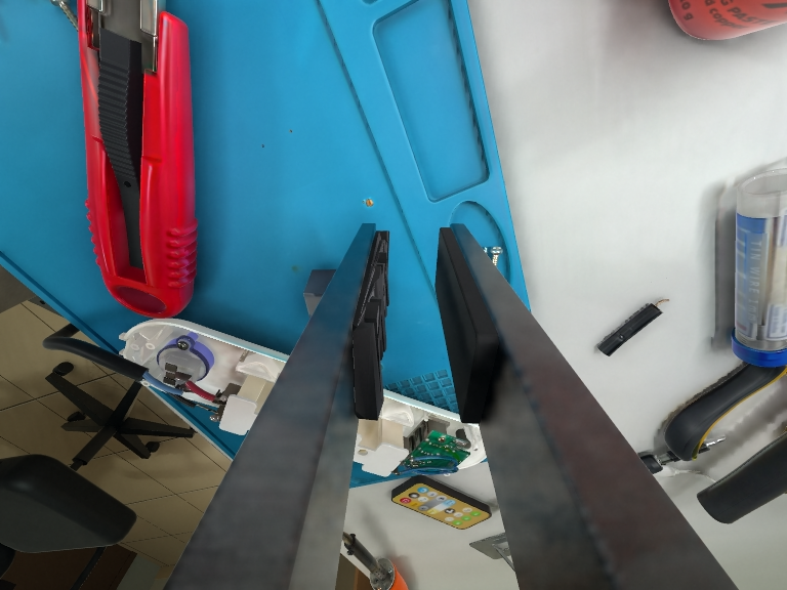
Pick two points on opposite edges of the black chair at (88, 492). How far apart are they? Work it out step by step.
True size ~ 43.1 cm
Endpoints: (30, 453), (134, 523)
Apparent size = sqrt((134 - 30)**2 + (523 - 453)**2) = 125 px
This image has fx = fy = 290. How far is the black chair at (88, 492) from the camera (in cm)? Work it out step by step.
Distance = focal length * true size / apparent size = 290 * 43.1 / 125 = 100.0 cm
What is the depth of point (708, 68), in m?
0.10
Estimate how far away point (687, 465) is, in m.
0.23
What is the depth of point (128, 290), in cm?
13.5
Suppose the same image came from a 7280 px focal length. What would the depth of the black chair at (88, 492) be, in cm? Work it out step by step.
Distance = focal length * true size / apparent size = 7280 * 43.1 / 125 = 2510.1 cm
